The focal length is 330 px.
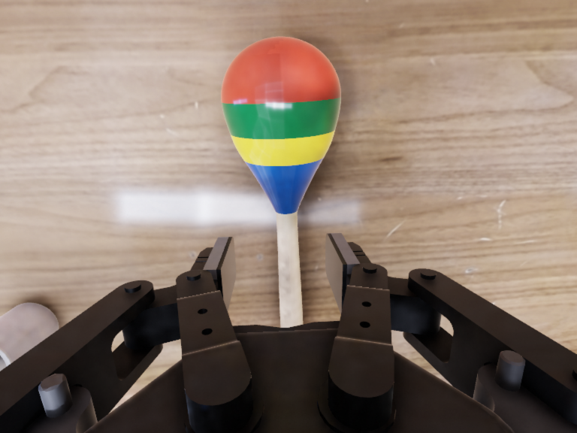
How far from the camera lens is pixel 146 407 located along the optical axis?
0.216 feet

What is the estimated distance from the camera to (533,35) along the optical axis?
7.88 inches

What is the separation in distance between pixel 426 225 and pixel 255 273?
0.397 feet

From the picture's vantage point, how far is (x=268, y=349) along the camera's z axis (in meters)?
0.081

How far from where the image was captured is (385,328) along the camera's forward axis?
0.256 ft

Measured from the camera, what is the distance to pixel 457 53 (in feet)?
0.659

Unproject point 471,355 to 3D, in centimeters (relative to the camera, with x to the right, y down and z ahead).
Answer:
(4.9, 3.7, 9.0)

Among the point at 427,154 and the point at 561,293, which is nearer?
the point at 427,154

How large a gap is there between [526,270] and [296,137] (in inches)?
7.92

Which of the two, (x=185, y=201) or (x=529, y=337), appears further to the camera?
(x=185, y=201)

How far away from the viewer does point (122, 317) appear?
0.312 feet

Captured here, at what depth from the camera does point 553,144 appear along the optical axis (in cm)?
21.7

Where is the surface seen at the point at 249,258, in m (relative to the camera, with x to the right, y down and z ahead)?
(-0.026, 0.028, 0.227)

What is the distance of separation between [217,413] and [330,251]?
0.098 meters

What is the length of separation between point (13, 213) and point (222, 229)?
0.133 metres

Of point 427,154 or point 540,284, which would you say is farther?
point 540,284

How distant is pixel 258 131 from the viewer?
15.4 cm
